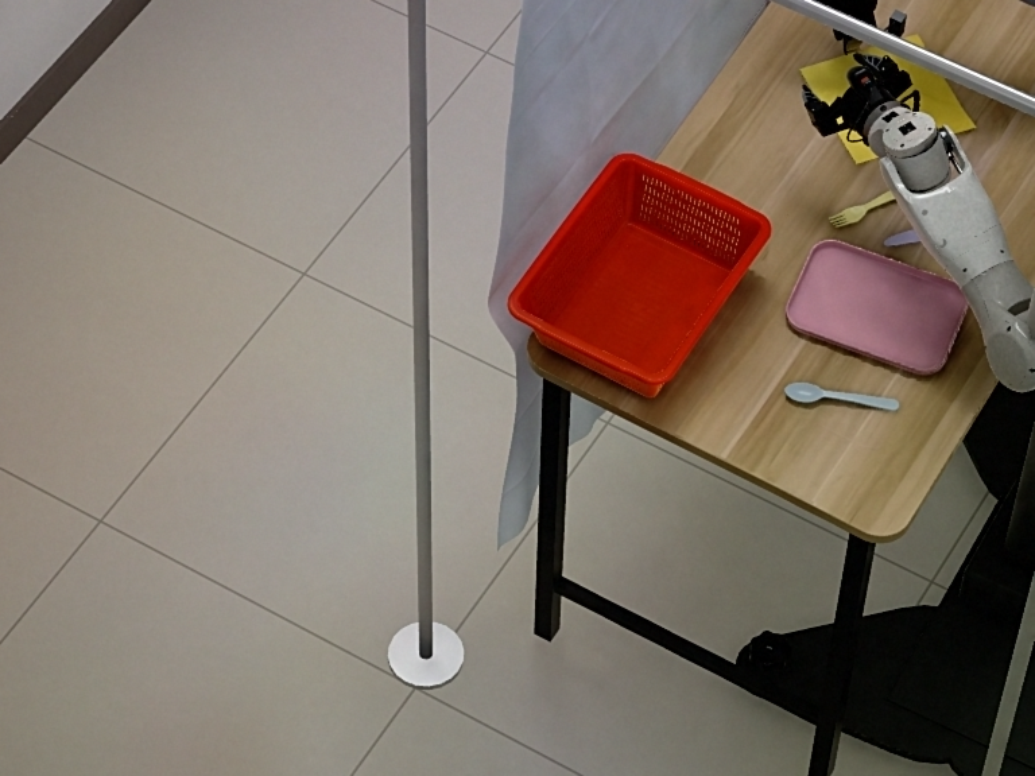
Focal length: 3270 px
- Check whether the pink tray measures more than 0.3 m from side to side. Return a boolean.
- False
